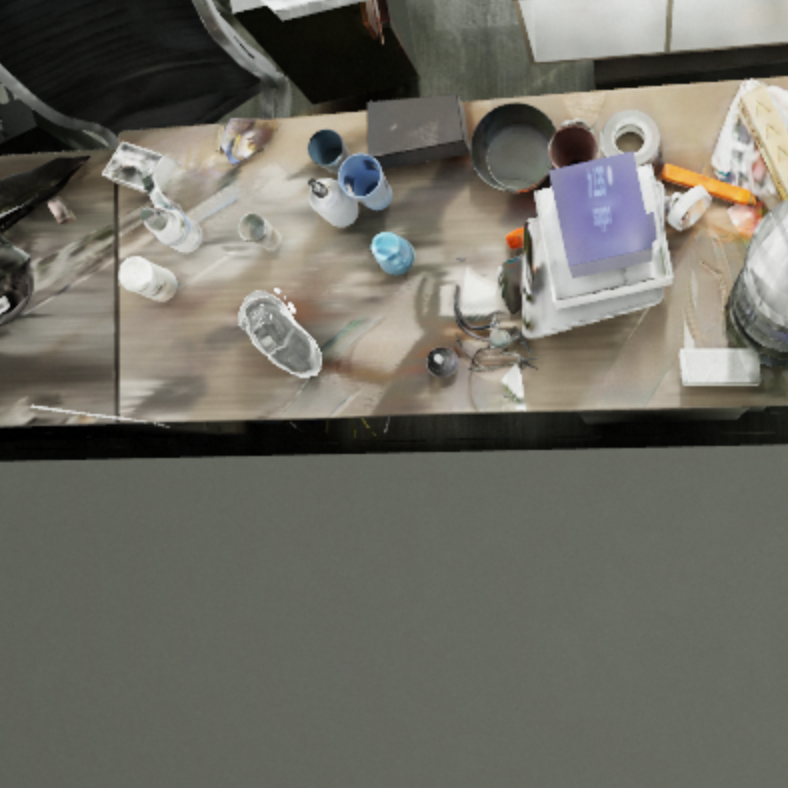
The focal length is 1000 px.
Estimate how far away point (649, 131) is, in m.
1.928
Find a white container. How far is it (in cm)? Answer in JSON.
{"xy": [545, 317], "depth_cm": 192.5}
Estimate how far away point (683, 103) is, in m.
1.967
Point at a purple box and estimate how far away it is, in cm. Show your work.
Pixel: (599, 211)
Edge pixels: (592, 160), (617, 267)
Span in pixels = sqrt((617 - 592)^2 + (267 - 160)^2) = 110 px
Real span: about 18.9 cm
Distance from the camera = focal length * real span / span in pixels = 1000 * 18.9 / 110 = 171.8 cm
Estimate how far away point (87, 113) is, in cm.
223.8
